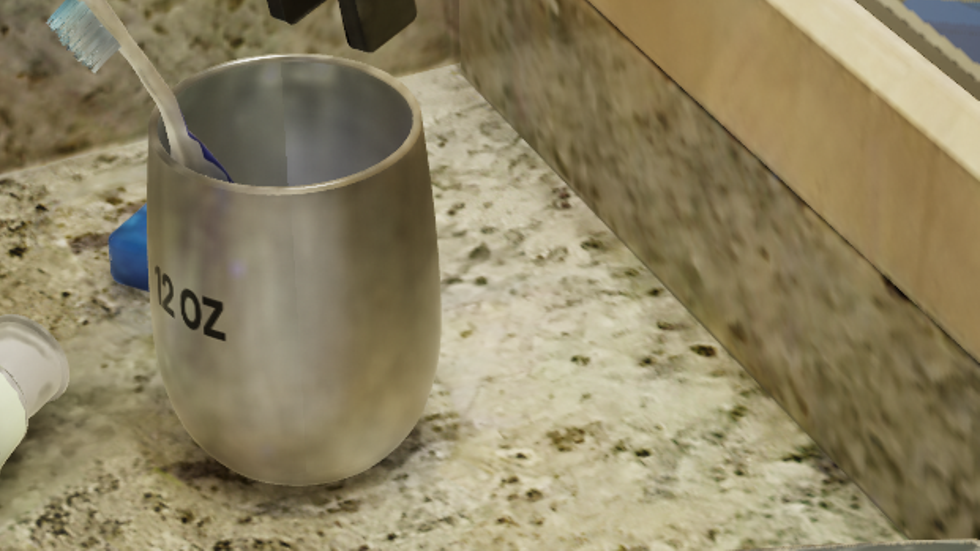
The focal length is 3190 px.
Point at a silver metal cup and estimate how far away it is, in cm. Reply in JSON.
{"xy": [261, 330], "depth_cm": 90.6}
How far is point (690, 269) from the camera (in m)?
1.014
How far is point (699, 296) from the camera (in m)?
1.013
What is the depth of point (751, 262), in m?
0.972
